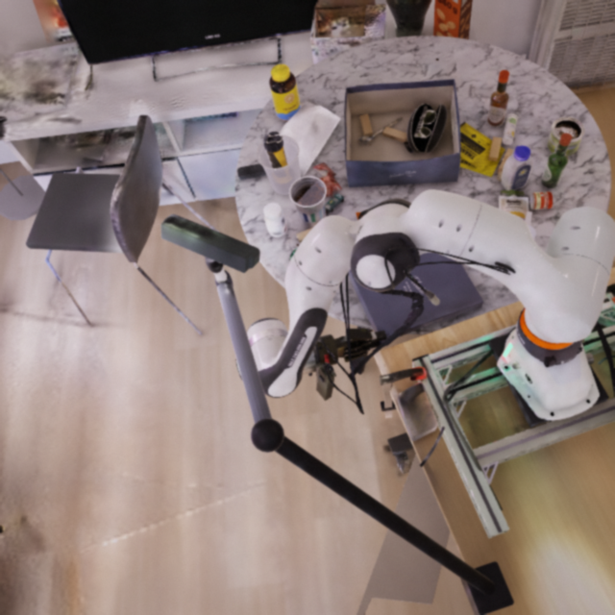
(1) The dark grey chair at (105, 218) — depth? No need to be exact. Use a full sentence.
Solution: The camera's distance to the dark grey chair at (105, 218) comes out to 7 ft.
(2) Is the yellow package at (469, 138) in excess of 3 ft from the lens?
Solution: yep
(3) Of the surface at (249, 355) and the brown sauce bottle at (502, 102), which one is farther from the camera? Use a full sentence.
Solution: Of the pair the brown sauce bottle at (502, 102) and the surface at (249, 355), the one farther out is the brown sauce bottle at (502, 102).
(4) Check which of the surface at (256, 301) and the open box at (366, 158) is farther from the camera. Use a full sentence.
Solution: Comparing the surface at (256, 301) with the open box at (366, 158), the object at greater depth is the surface at (256, 301).
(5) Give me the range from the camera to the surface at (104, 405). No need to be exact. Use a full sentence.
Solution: Along the camera's viewing axis, the surface at (104, 405) is 8 ft out.
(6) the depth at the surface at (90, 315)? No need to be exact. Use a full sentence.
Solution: From the lens, the surface at (90, 315) is about 8 ft away.
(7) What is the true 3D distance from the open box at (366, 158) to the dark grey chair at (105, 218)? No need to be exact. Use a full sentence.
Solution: Going straight from the open box at (366, 158) to the dark grey chair at (105, 218) covers 3 ft.
